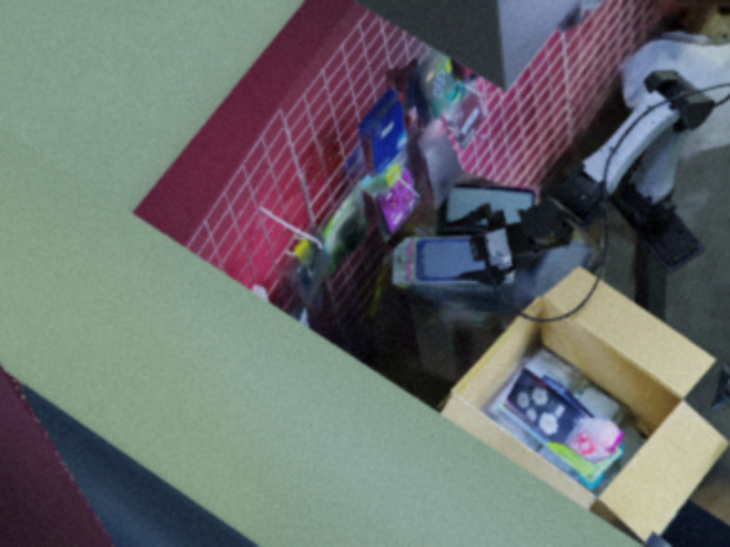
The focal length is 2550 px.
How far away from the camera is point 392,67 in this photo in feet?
14.31

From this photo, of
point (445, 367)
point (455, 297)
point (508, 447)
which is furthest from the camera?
point (445, 367)

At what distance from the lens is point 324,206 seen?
4420 millimetres

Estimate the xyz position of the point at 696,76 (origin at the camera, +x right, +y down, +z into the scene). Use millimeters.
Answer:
(709, -421, 5455)

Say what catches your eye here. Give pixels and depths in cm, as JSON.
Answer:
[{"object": "hanging blue case package", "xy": [384, 135], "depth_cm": 424.6}]

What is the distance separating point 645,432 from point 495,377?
29.7 cm

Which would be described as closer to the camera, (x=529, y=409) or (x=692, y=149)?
(x=529, y=409)

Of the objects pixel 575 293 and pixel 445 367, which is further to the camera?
pixel 445 367

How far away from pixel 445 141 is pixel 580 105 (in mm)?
987

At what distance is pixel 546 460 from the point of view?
4163 mm

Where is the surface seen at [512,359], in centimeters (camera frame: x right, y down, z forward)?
(25.4, 14.9, 439.6)

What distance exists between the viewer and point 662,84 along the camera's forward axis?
4298 millimetres

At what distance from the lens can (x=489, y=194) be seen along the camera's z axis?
15.349 feet

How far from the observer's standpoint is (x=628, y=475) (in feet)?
13.60

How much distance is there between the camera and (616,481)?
162.96 inches

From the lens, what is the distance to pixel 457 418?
4233 mm

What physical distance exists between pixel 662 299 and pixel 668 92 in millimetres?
749

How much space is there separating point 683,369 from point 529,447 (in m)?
0.30
